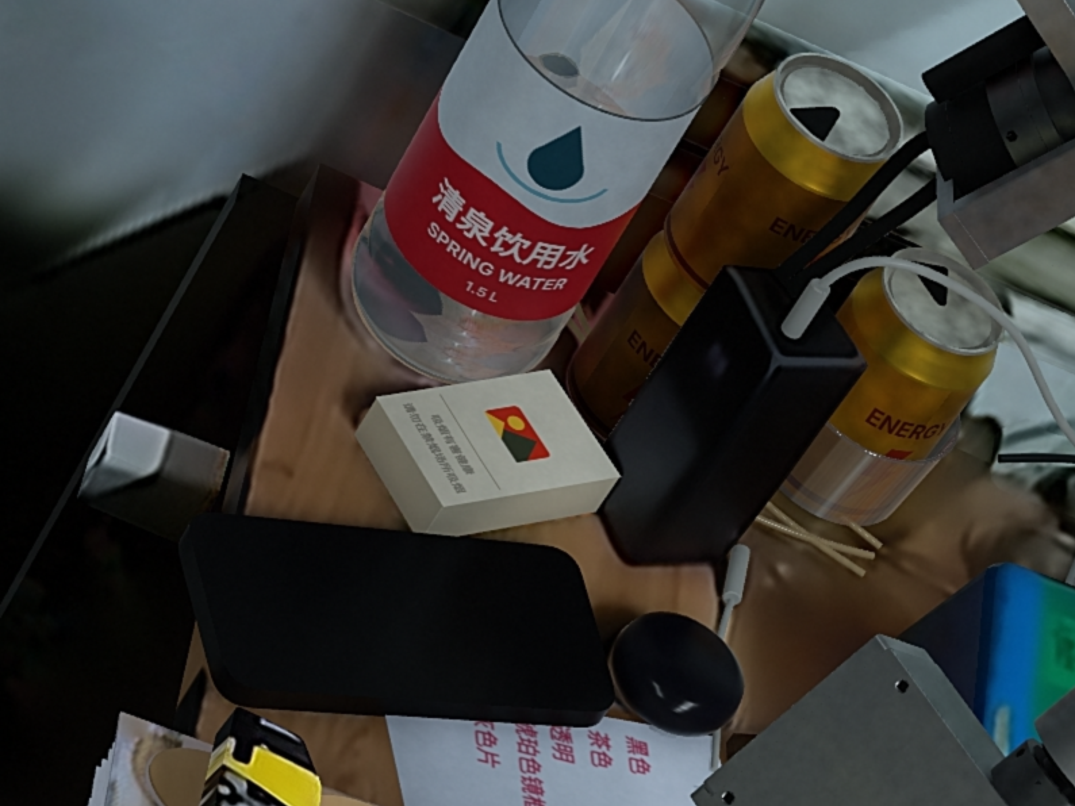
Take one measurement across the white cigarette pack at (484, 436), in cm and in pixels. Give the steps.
Real size ~ 6.2 cm
Opposite edges: (475, 381), (499, 528)
Apparent size = sqrt((499 - 475)**2 + (528 - 381)**2) = 149 px
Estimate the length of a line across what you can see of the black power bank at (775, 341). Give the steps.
Real size ~ 6.8 cm
Opposite edges: (705, 291), (847, 394)
Apparent size = sqrt((847 - 705)**2 + (394 - 291)**2) = 175 px
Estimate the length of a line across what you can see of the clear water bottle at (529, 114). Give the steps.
Real size ~ 8.9 cm
Opposite edges: (451, 68), (651, 185)
Apparent size = sqrt((651 - 451)**2 + (185 - 68)**2) = 232 px
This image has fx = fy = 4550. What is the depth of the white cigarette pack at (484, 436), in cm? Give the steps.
Depth = focal length * real size / apparent size = 4550 * 6.2 / 149 = 189.3 cm
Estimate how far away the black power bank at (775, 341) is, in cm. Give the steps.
Depth = focal length * real size / apparent size = 4550 * 6.8 / 175 = 176.8 cm
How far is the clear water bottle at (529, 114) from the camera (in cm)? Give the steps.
Depth = focal length * real size / apparent size = 4550 * 8.9 / 232 = 174.5 cm
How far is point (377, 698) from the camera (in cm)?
168.2
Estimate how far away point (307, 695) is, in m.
1.669
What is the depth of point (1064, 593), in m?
1.708
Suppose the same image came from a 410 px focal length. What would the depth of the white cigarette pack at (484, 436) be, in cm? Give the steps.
Depth = focal length * real size / apparent size = 410 * 6.2 / 149 = 17.1 cm
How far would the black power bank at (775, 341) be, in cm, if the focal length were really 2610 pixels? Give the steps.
Depth = focal length * real size / apparent size = 2610 * 6.8 / 175 = 101.4 cm
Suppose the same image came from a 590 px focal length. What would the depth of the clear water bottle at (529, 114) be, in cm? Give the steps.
Depth = focal length * real size / apparent size = 590 * 8.9 / 232 = 22.6 cm
